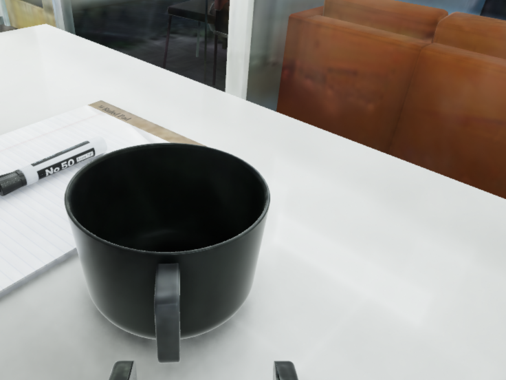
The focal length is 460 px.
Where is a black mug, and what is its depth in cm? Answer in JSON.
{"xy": [161, 235], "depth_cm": 37.3}
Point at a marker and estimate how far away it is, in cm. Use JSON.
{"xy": [68, 161], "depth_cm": 44.1}
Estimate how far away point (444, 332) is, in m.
0.318
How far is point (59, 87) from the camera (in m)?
0.626
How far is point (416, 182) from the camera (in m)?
0.472
